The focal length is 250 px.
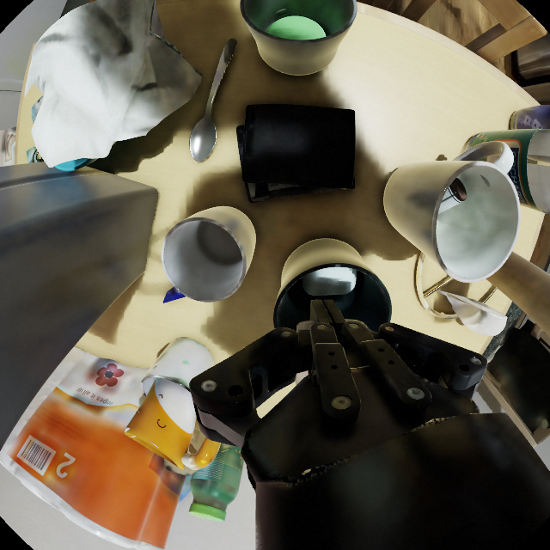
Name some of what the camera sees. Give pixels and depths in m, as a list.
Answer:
- white curved sheet [476,320]: 0.250 m
- orange container [158,418]: 0.237 m
- black wallet [326,142]: 0.213 m
- white cloth [101,65]: 0.121 m
- white mug [216,253]: 0.282 m

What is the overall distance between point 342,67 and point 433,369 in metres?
0.277

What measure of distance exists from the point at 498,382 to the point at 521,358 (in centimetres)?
13.0

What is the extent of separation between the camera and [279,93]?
211 millimetres

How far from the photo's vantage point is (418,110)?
0.202m

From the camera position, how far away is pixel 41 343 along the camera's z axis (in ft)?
0.391

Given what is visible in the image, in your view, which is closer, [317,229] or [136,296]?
[317,229]

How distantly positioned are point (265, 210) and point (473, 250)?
0.212 meters

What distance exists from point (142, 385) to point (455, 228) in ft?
1.345

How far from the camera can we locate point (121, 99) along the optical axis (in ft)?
0.471

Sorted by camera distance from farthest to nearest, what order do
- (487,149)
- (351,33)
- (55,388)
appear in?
1. (55,388)
2. (351,33)
3. (487,149)

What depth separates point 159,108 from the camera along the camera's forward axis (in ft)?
0.551

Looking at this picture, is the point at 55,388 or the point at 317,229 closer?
the point at 317,229

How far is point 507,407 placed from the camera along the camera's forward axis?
1.855 feet

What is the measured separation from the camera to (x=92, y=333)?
1.213 ft

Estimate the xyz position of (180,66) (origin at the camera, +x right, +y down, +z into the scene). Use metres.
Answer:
(-0.082, -0.180, 0.154)

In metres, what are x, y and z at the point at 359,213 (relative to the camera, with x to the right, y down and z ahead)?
(0.092, -0.066, 0.257)

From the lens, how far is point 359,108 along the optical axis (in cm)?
21.0
